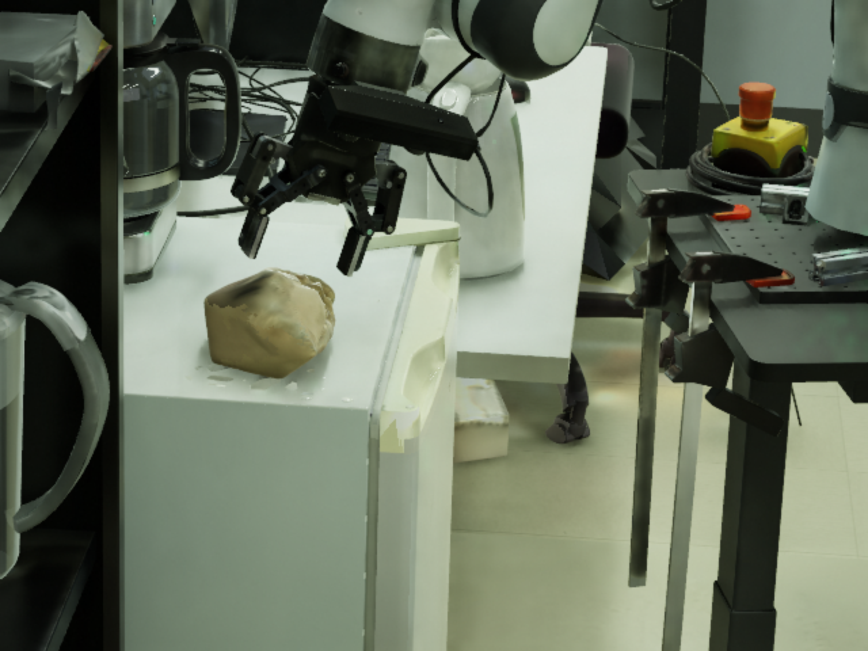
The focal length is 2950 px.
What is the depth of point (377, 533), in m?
2.519
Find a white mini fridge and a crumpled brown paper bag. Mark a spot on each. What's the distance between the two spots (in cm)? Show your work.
White mini fridge: pixel (407, 444), depth ≈ 248.9 cm
Crumpled brown paper bag: pixel (289, 304), depth ≈ 253.3 cm
Gap across the image ≈ 15.6 cm
Depth gap = 253.3 − 248.9 = 4.4 cm
Straight-line distance = √(gap across the image² + depth gap²) = √(15.6² + 4.4²) = 16.2 cm
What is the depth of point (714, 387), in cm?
287.2
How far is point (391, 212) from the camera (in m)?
2.513
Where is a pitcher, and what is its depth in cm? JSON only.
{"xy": [11, 425], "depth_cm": 237.5}
